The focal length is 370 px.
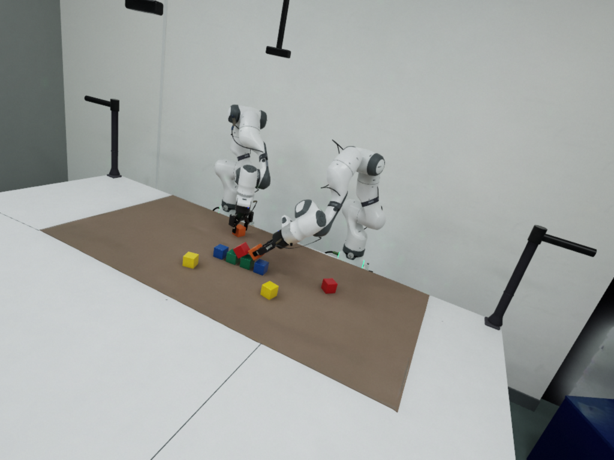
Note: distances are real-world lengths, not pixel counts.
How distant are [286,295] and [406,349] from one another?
50.5 cm

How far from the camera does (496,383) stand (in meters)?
1.28

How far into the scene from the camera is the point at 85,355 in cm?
102.9

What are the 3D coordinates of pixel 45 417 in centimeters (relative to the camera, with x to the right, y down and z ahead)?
(-60.1, 43.2, 84.5)

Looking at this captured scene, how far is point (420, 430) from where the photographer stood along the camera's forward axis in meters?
1.02

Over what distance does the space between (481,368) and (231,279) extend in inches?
39.89

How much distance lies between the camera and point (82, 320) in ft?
3.77

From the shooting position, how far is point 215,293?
141.8cm

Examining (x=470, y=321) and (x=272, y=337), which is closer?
(x=272, y=337)

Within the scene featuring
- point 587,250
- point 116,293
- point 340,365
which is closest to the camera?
point 340,365

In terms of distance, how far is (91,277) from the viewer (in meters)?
1.36

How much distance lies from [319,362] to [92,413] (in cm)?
63.5

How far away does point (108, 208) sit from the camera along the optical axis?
75.42 inches

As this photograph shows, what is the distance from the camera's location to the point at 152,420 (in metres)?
0.89

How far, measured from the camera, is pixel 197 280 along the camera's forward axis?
147.9 cm

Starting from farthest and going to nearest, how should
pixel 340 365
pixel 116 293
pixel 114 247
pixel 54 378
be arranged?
pixel 114 247, pixel 116 293, pixel 340 365, pixel 54 378

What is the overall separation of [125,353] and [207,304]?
335 mm

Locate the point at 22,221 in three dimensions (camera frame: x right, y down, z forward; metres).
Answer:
(-1.256, -0.038, 1.624)

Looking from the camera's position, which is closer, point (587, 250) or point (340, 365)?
point (340, 365)

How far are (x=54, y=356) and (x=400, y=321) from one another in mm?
1180

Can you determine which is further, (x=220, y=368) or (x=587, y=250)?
(x=587, y=250)

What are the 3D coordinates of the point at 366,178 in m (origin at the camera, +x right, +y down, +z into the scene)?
(0.289, -0.251, 1.783)

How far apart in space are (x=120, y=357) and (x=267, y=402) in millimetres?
440
